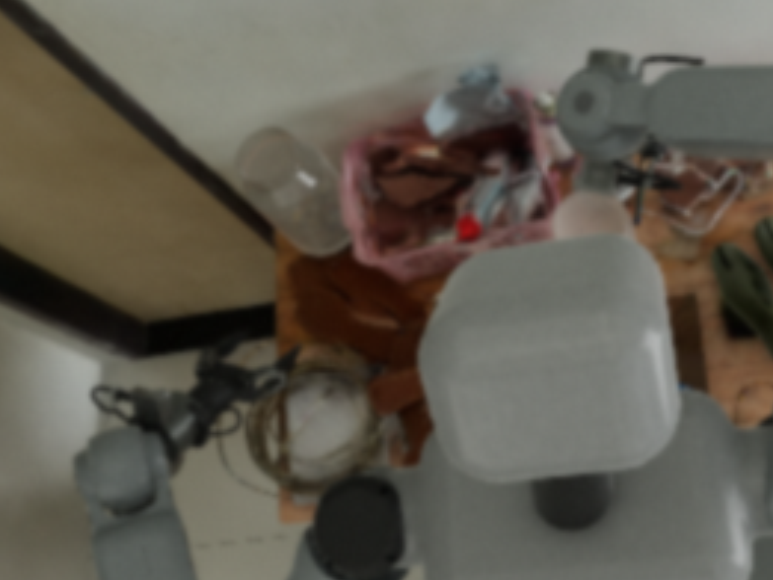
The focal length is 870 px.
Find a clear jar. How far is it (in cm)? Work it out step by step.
Position in the image: (291, 179)
Opposite edges: (266, 221), (328, 160)
Size in the image = sqrt((328 - 266)^2 + (221 - 160)^2) = 87 px
True size ≈ 14.7 cm
Depth = focal length * true size / size in the image = 870 * 14.7 / 87 = 147.0 cm
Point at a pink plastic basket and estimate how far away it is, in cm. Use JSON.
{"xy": [416, 131], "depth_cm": 150.6}
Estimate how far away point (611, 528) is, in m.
0.766
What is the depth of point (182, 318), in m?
2.582
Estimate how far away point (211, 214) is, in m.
2.007
